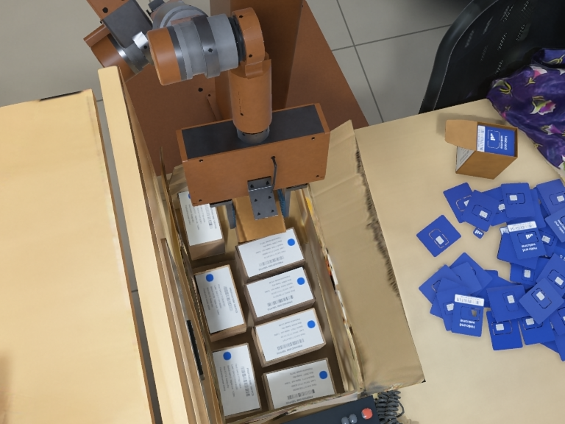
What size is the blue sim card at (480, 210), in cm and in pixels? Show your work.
Physical size ≈ 4.4 cm
Edge pixels: (467, 204), (494, 217)
Size in the image = √((494 − 467)² + (217 − 204)²) = 30 px
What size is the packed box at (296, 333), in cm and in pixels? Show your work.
Physical size ≈ 8.7 cm
Edge pixels: (256, 347), (320, 326)
Size in the image = √((320 − 256)² + (347 − 326)²) = 67 px
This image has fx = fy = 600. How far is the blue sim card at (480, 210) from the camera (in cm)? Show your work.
Distance from the camera = focal length × physical size ÷ size in the image = 600 × 4.4 ÷ 30 = 88.0 cm
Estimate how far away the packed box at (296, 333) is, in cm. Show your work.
Distance from the camera = focal length × physical size ÷ size in the image = 600 × 8.7 ÷ 67 = 77.9 cm
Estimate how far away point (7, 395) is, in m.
0.517
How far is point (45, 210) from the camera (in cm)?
57.5
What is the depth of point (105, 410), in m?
0.519
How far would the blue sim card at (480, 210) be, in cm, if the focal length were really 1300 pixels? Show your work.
Distance from the camera = focal length × physical size ÷ size in the image = 1300 × 4.4 ÷ 30 = 190.7 cm
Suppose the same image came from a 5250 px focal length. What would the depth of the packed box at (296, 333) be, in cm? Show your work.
Distance from the camera = focal length × physical size ÷ size in the image = 5250 × 8.7 ÷ 67 = 681.7 cm
